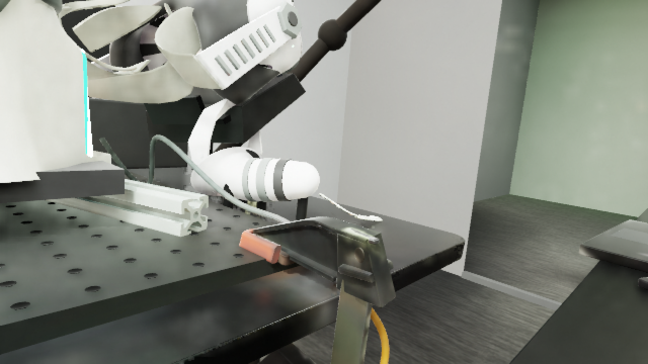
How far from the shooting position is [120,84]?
0.359 metres

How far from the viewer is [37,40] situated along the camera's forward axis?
226mm

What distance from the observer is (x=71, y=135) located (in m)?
0.254

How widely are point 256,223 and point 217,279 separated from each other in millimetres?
97

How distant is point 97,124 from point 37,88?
318 mm

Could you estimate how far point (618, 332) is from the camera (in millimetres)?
353

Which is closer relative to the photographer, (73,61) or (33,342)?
(33,342)

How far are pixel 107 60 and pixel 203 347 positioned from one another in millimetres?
373

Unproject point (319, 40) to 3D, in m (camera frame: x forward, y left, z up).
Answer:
(0.602, 0.007, 0.220)

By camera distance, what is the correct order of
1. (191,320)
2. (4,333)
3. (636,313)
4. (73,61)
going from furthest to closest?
1. (636,313)
2. (73,61)
3. (191,320)
4. (4,333)

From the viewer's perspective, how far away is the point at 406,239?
324mm

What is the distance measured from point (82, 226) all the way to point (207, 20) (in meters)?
0.185

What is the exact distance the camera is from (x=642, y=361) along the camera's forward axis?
308 mm

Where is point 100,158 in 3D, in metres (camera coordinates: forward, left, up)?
(0.285, 0.164, 0.018)

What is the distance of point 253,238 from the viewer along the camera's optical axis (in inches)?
9.33

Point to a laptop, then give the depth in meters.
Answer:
(612,247), 0.578 meters

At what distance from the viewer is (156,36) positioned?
1.011 ft

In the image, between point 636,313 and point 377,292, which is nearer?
point 377,292
